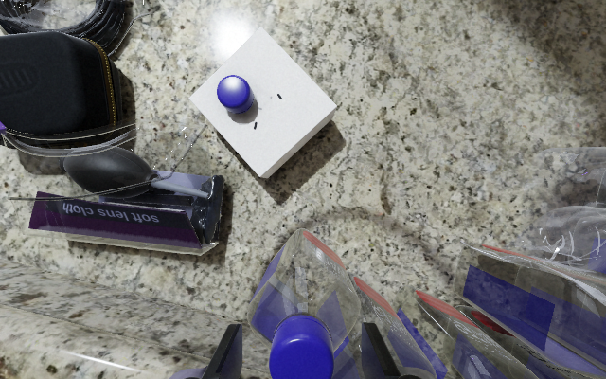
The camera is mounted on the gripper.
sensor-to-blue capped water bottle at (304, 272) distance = 16.5 centimeters.
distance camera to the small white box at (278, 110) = 25.7 centimeters.
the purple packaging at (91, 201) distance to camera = 23.2 centimeters.
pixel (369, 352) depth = 11.1 centimeters.
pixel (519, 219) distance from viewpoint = 29.9 centimeters.
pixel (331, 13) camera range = 30.2 centimeters.
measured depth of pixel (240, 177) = 30.4 centimeters.
